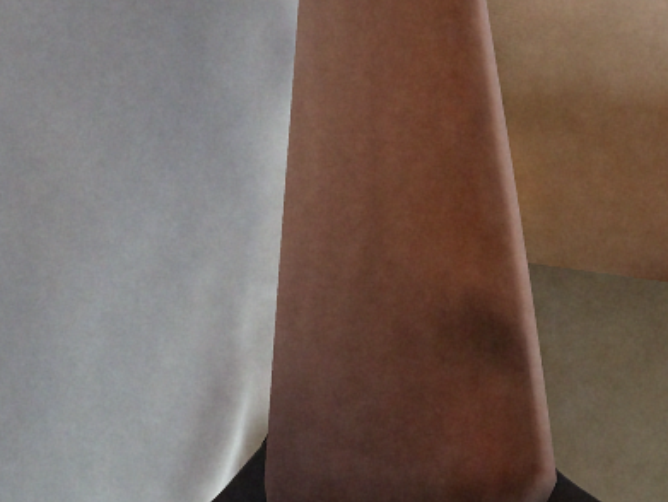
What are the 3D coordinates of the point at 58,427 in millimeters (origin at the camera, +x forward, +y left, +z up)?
(146, 56, -36)

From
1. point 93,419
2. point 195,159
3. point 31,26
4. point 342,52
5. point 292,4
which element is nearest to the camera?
point 342,52

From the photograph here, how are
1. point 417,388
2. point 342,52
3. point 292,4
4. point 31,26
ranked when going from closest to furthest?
point 417,388 → point 342,52 → point 31,26 → point 292,4

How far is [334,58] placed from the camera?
0.09 meters

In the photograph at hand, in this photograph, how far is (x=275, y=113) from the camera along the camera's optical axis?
0.25m

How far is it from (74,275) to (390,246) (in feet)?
0.29

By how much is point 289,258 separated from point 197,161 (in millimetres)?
120

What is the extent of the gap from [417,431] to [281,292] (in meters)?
0.02

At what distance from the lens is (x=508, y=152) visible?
9.2 cm

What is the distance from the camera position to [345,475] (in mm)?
65

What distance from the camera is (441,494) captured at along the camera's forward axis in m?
0.06

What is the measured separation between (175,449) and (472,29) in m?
0.16

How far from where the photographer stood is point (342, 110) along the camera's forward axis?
0.284ft

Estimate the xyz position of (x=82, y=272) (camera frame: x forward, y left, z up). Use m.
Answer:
(0.146, 0.052, -0.004)

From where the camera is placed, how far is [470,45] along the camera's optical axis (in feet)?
0.31

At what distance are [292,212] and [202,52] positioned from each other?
4.67 inches

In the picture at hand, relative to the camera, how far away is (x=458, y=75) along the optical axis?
0.09 meters

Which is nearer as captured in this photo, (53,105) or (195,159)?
(53,105)

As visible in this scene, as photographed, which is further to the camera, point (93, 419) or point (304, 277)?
point (93, 419)

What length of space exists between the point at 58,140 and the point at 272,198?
0.14 m

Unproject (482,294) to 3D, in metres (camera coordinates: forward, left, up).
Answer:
(0.074, -0.017, -0.005)

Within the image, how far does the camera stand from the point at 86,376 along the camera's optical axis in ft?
0.51

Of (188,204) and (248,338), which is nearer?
(188,204)
